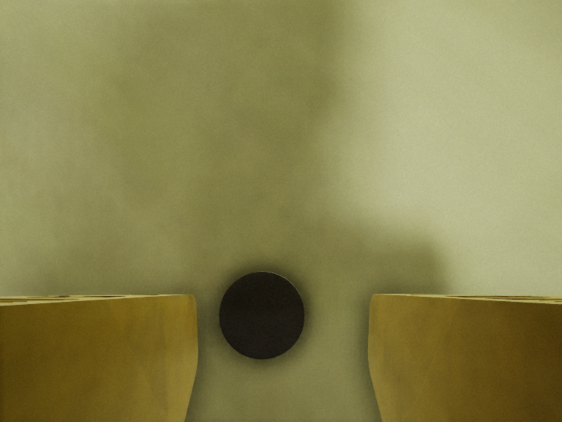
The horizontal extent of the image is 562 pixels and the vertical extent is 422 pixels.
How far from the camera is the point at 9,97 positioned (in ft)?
0.365

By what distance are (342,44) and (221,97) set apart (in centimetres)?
3.2

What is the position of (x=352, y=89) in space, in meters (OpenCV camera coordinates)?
(0.017, -0.029, 0.109)

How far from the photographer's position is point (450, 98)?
10.8cm

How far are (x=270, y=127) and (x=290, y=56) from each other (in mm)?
19

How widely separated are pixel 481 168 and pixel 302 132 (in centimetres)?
4.3

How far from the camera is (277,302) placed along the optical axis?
0.100 m

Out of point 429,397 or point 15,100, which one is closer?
point 429,397

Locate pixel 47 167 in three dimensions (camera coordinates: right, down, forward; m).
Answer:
(-0.056, -0.011, 0.109)

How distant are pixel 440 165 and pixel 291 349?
55 millimetres

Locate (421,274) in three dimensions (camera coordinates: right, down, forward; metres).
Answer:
(0.032, 0.015, 0.104)

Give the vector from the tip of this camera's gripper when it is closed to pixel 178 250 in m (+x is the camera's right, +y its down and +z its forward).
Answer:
(-0.024, -0.013, 0.021)

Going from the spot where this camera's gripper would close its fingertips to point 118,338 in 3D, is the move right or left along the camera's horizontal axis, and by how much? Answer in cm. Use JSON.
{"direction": "left", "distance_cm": 1.8}

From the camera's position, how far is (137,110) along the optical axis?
110 millimetres

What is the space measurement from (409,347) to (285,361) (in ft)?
0.153

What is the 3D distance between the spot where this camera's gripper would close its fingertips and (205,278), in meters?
0.028

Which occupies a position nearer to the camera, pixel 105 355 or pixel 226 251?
pixel 105 355

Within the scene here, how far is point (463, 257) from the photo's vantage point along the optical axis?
104 millimetres

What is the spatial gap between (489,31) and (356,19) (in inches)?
1.28

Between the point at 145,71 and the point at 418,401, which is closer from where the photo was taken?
the point at 418,401

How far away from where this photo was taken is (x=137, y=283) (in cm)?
10.5

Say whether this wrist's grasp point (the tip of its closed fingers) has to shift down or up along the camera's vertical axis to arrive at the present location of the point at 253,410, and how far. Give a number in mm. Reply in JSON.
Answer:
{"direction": "down", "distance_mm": 23}

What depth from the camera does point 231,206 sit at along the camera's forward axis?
0.107 metres

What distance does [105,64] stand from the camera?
0.367 feet

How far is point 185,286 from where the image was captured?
105mm
